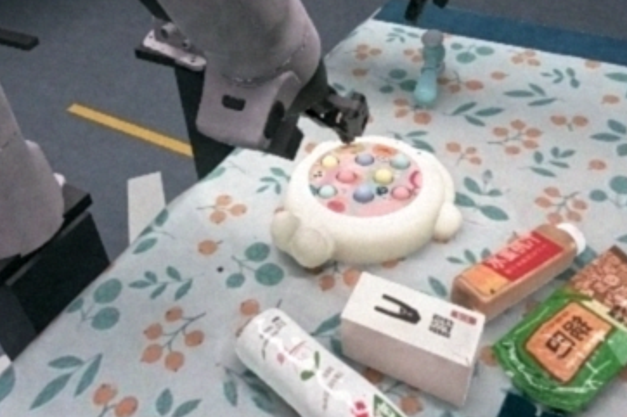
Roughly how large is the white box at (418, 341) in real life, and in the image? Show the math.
Actual size ≈ 12.9 cm
Opposite edges: (341, 313), (476, 362)
Size in the image = √((476 − 341)² + (362 − 313)²) = 144 px
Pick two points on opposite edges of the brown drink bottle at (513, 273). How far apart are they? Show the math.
Actual size ≈ 5.4 cm
Opposite edges: (499, 251), (528, 295)
Size in the image = √((528 − 499)² + (295 − 251)²) = 53 px
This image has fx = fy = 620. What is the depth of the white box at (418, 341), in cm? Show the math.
Distance = focal length × actual size / size in the image = 620 × 12.9 / 144 = 55.5 cm
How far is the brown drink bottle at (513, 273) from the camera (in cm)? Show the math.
Distance = focal length × actual size / size in the image = 620 × 5.4 / 53 = 63.2 cm
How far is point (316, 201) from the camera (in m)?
0.74
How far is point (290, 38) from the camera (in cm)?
47.3
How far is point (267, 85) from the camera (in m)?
0.49
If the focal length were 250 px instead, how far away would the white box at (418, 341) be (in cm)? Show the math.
Distance = focal length × actual size / size in the image = 250 × 12.9 / 144 = 22.4 cm
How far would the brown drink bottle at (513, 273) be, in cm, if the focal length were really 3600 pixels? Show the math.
Distance = focal length × actual size / size in the image = 3600 × 5.4 / 53 = 366.8 cm
